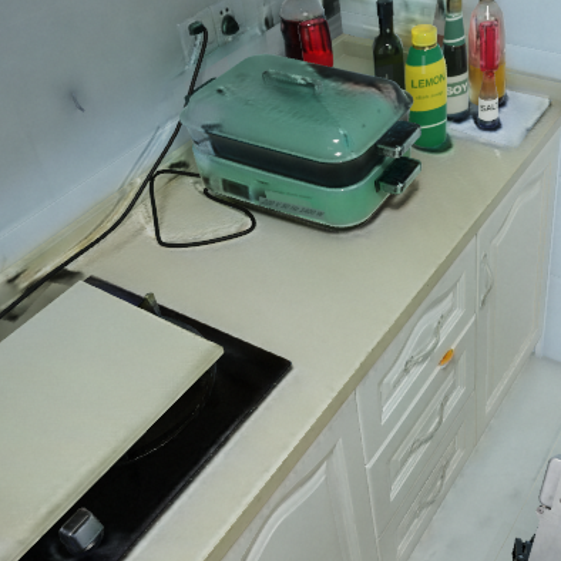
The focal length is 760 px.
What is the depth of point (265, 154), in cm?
128.4
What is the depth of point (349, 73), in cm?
138.3
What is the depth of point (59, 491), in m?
0.864
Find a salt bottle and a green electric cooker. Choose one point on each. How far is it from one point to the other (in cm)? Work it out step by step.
Salt bottle: at (489, 93), depth ~ 152.9 cm
Green electric cooker: at (282, 127), depth ~ 125.2 cm
Difference in the image plane ~ 39.1 cm
Depth difference = 152.9 - 125.2 = 27.7 cm
Total distance = sqrt(difference in the image plane**2 + depth difference**2) = sqrt(39.1**2 + 27.7**2) = 47.9 cm
